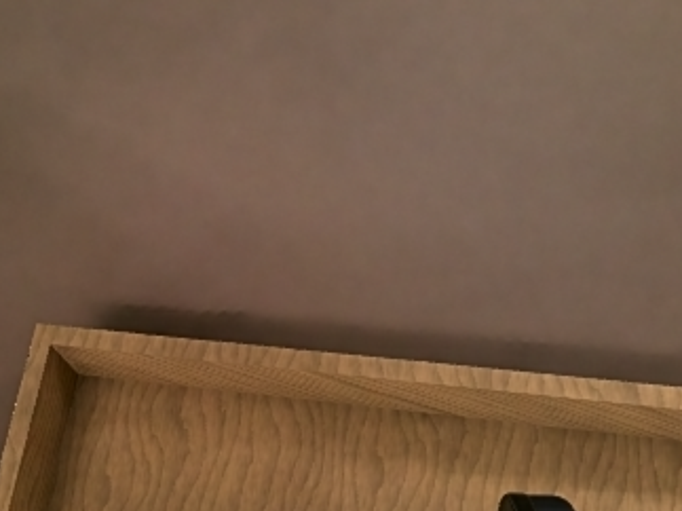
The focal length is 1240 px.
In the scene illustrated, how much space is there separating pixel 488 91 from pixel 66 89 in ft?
0.640

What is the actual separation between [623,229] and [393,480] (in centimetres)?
13.7

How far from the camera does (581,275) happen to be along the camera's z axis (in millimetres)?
502

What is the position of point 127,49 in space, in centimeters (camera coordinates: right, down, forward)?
(-10.1, -9.8, 58.0)

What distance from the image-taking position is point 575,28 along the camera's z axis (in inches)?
21.69

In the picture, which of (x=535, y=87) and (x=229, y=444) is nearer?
(x=229, y=444)

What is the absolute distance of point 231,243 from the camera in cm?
52.9

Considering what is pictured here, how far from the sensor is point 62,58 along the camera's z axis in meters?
0.583

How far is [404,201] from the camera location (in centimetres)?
52.6

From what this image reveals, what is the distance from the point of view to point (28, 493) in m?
0.466

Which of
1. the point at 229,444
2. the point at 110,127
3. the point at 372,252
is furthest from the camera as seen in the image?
the point at 110,127

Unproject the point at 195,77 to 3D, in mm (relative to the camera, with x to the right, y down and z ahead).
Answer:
(-67, -82, 568)

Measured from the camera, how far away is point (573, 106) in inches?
21.05

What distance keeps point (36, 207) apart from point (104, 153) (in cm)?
4.0

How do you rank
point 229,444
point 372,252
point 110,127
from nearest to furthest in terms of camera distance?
1. point 229,444
2. point 372,252
3. point 110,127

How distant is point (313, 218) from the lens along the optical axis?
528mm

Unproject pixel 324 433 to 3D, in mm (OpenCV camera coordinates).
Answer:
(-7, 69, 483)

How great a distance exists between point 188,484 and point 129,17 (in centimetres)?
23.4

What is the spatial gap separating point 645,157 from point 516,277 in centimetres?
7.4

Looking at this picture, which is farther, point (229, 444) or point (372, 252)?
point (372, 252)

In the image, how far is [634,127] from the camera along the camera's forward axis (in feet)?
1.727

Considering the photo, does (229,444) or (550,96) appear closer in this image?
(229,444)

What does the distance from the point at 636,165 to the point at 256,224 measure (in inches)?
6.21
